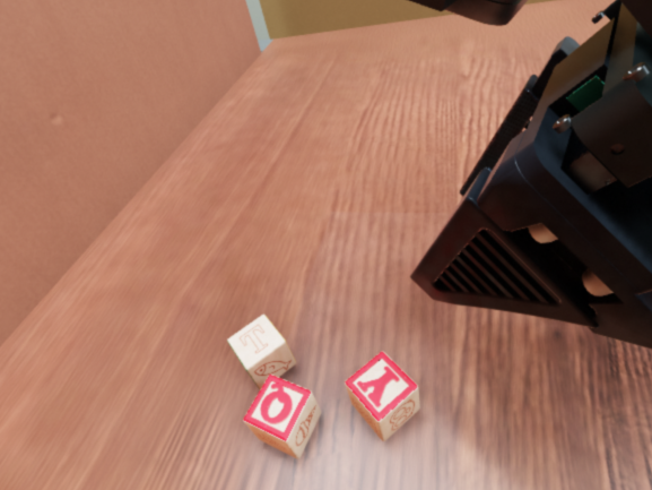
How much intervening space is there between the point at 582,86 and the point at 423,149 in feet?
1.12

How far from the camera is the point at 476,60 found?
558 millimetres

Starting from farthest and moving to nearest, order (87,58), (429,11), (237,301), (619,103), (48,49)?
(429,11) → (87,58) → (48,49) → (237,301) → (619,103)

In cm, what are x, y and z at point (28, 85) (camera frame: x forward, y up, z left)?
(35.4, 14.5, 27.0)

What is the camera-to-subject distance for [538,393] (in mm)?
231

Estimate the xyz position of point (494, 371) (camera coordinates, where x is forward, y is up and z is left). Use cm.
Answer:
(24.5, -7.8, -10.4)

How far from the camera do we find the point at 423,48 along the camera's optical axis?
0.63 meters

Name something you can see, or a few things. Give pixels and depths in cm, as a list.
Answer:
- block [392, 407]: 21.1 cm

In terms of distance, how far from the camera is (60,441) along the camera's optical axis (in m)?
0.27

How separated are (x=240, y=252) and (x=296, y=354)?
0.13 meters

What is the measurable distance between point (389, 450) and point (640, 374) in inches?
5.91

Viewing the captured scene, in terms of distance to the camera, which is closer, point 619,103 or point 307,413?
point 619,103

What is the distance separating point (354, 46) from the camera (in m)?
0.69

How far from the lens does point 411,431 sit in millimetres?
230

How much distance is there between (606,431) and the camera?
211 millimetres

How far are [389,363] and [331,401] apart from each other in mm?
51

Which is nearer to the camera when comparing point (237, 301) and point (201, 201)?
point (237, 301)

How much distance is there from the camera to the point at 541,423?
220 millimetres
